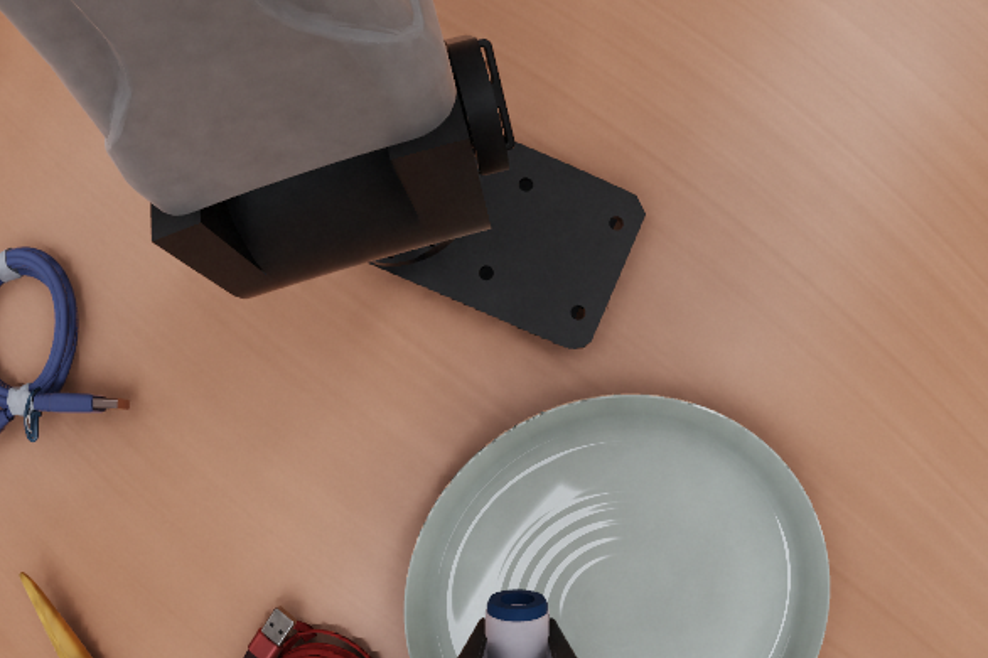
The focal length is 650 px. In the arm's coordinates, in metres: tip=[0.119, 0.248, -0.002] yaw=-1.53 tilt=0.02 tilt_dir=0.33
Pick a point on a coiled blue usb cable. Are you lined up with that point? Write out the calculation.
Coiled blue usb cable: at (58, 366)
Going straight down, the gripper lands at: (520, 564)
Offset right in the picture ≈ -0.219 m
Offset up in the picture ≈ 0.083 m
Picture right, in the arm's axes = (cos(yaw), sin(yaw)) = (cos(-1.53), sin(-1.53)) = (0.041, -0.999)
Picture up, in the arm's axes = (-sin(yaw), cos(yaw)) = (0.999, 0.041)
Move = offset right * picture right + offset up * picture up = -0.219 * (0.041, -0.999) + 0.083 * (0.999, 0.041) = (0.074, 0.222) m
Target = tip + move = (0.119, 0.248) + (0.074, 0.222) = (0.193, 0.470) m
Distance to move = sqrt(0.074^2 + 0.222^2) = 0.234 m
Lined up (within 0.02 m)? 0.234 >= 0.02, so no
